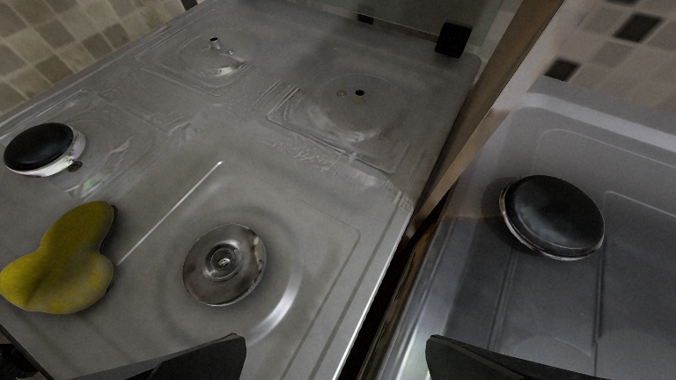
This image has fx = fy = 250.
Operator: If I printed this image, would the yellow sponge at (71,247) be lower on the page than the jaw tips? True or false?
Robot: False.
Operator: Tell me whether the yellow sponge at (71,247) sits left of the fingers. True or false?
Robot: true
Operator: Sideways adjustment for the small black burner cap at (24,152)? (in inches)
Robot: With respect to the gripper tips, the lateral displacement of the small black burner cap at (24,152) is 12.8 in to the left.
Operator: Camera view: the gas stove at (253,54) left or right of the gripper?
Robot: The side of the gripper that the gas stove at (253,54) is on is the left.
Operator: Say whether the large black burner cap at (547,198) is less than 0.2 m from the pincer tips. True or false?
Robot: false
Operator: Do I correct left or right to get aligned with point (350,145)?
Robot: Compared with the jaws, point (350,145) is off to the right.
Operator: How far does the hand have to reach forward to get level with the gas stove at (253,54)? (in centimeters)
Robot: The remaining forward travel before the fingers are even with the gas stove at (253,54) is 37.5 cm.
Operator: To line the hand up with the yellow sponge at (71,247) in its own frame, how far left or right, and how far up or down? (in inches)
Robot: The sideways and vertical offset from the gripper's axis to the yellow sponge at (71,247) is 9.1 in to the left and 1.2 in down.
